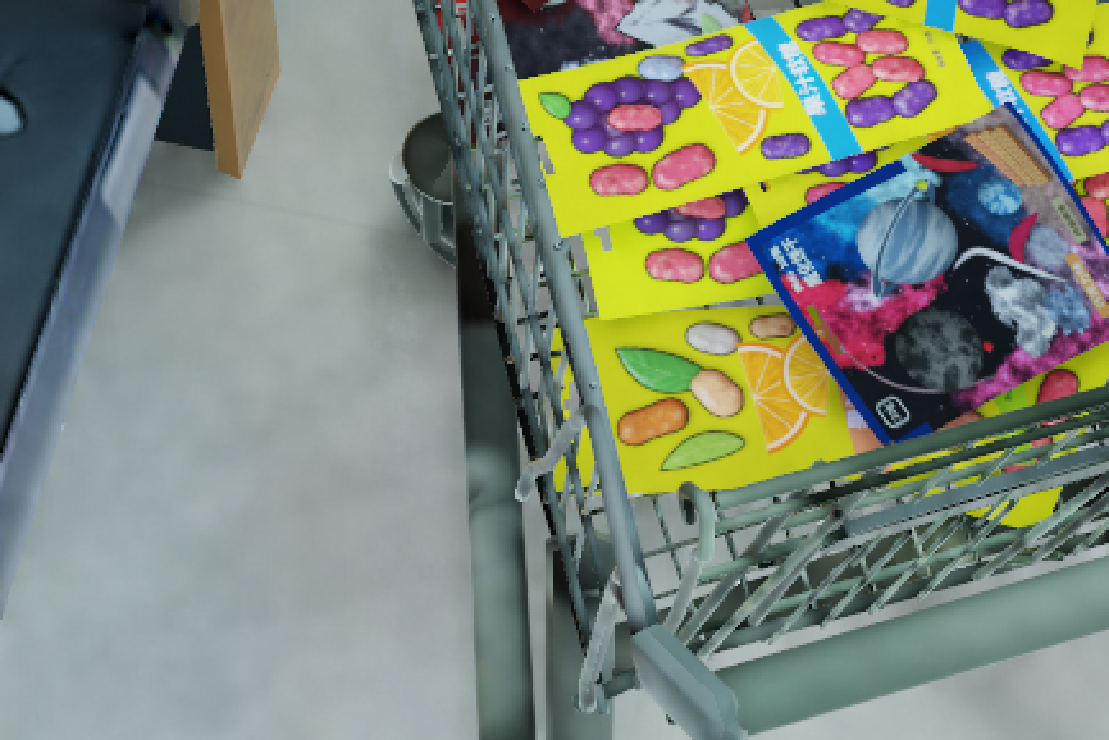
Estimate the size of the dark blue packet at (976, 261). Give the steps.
Actual span ≈ 15.8 cm
Opposite edges: (813, 348), (1082, 206)
Span in the image = sqrt((1082 - 813)^2 + (348 - 206)^2) = 304 px
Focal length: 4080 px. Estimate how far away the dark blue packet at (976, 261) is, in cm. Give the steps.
Depth = focal length * actual span / span in the image = 4080 * 15.8 / 304 = 212.1 cm
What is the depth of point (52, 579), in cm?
243.9
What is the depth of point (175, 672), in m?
2.409
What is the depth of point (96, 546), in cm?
245.2
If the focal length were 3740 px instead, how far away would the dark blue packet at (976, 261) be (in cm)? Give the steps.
Depth = focal length * actual span / span in the image = 3740 * 15.8 / 304 = 194.4 cm
